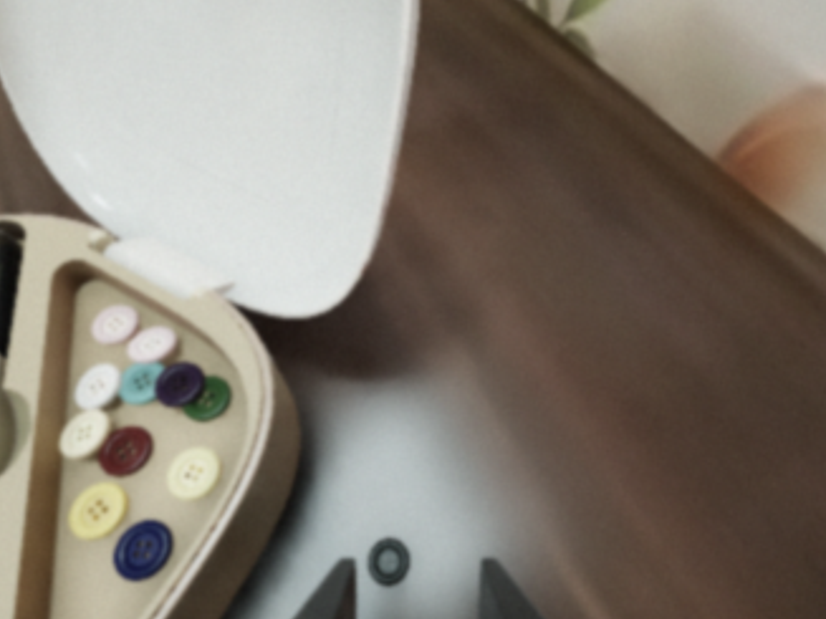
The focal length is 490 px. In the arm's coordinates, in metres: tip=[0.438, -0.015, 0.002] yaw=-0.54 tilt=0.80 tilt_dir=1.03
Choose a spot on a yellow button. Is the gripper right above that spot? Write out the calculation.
Yellow button: at (97, 496)
Going straight down, the gripper lands at: (417, 586)
Offset right in the image: about -0.068 m
Offset up in the image: about 0.016 m
Image right, in the arm's axes = (cos(yaw), sin(yaw)) = (cos(-0.54), sin(-0.54)) = (0.858, -0.514)
Image up, in the arm's axes = (-sin(yaw), cos(yaw)) = (0.514, 0.858)
Move = offset right * image right + offset up * image up = -0.068 * (0.858, -0.514) + 0.016 * (0.514, 0.858) = (-0.050, 0.049) m
Goal = tip + move = (0.438, -0.015) + (-0.050, 0.049) = (0.388, 0.034) m
Length of the move = sqrt((-0.050)^2 + 0.049^2) = 0.070 m
Lined up (within 0.02 m)? 0.070 >= 0.02, so no
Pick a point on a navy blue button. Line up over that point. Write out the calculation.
Navy blue button: at (130, 544)
Going straight down, the gripper lands at: (417, 586)
Offset right in the image: about -0.059 m
Offset up in the image: about 0.007 m
Image right, in the arm's axes = (cos(yaw), sin(yaw)) = (cos(-0.54), sin(-0.54)) = (0.858, -0.514)
Image up, in the arm's axes = (-sin(yaw), cos(yaw)) = (0.514, 0.858)
Move = offset right * image right + offset up * image up = -0.059 * (0.858, -0.514) + 0.007 * (0.514, 0.858) = (-0.047, 0.036) m
Goal = tip + move = (0.438, -0.015) + (-0.047, 0.036) = (0.391, 0.021) m
Length of the move = sqrt((-0.047)^2 + 0.036^2) = 0.059 m
Lined up to begin with (within 0.02 m)? 0.059 >= 0.02, so no
